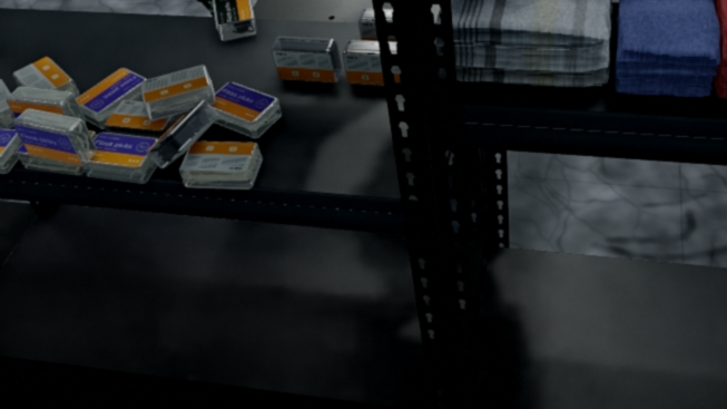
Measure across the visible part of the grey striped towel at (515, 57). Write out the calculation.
Physical span ≈ 14.9 cm
Edge pixels: (463, 65), (608, 43)
Apparent span = √((608 − 463)² + (65 − 43)²) = 147 px
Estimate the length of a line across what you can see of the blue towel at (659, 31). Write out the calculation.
Physical span ≈ 10.0 cm
Edge pixels: (616, 29), (720, 34)
Apparent span = √((720 − 616)² + (34 − 29)²) = 104 px
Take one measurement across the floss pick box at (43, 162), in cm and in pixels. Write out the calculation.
Physical span ≈ 7.7 cm
Edge pixels: (15, 152), (73, 174)
Apparent span = √((73 − 15)² + (174 − 152)²) = 62 px
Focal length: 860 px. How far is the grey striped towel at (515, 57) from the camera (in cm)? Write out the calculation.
Depth = focal length × physical span / apparent span = 860 × 14.9 / 147 = 87.2 cm
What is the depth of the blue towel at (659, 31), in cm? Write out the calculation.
Depth = focal length × physical span / apparent span = 860 × 10.0 / 104 = 82.7 cm
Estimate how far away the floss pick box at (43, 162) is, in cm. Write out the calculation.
Depth = focal length × physical span / apparent span = 860 × 7.7 / 62 = 106.8 cm
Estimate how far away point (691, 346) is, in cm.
138.9
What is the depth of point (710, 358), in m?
1.370
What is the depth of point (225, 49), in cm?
126.1
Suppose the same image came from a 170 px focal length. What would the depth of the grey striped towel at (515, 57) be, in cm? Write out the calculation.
Depth = focal length × physical span / apparent span = 170 × 14.9 / 147 = 17.2 cm
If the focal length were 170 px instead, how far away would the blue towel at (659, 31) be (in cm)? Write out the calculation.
Depth = focal length × physical span / apparent span = 170 × 10.0 / 104 = 16.3 cm
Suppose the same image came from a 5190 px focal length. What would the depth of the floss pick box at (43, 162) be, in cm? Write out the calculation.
Depth = focal length × physical span / apparent span = 5190 × 7.7 / 62 = 644.6 cm
